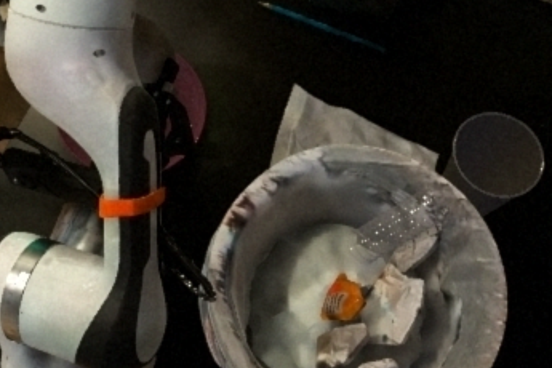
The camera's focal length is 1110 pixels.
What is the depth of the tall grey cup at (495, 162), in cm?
119.4
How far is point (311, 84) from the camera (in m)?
1.416
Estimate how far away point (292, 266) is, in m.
1.120
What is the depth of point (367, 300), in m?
1.094
